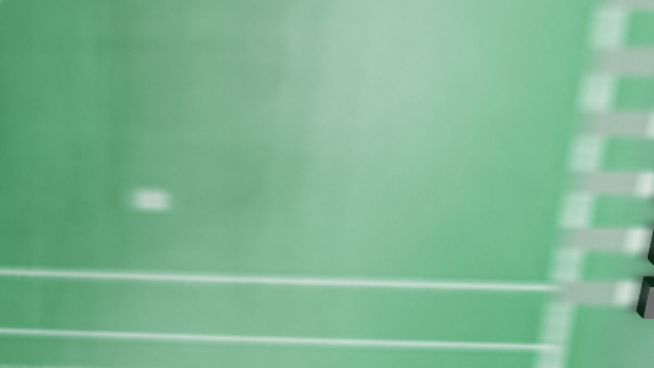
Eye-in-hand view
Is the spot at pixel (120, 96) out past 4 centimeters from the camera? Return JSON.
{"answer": true}

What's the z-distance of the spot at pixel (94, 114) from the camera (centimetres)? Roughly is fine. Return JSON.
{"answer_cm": 8}

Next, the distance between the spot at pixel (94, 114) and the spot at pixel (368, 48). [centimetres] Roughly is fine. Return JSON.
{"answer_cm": 2}

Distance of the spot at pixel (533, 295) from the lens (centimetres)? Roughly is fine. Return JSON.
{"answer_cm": 9}

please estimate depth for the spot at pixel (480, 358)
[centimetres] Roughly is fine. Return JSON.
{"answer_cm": 9}

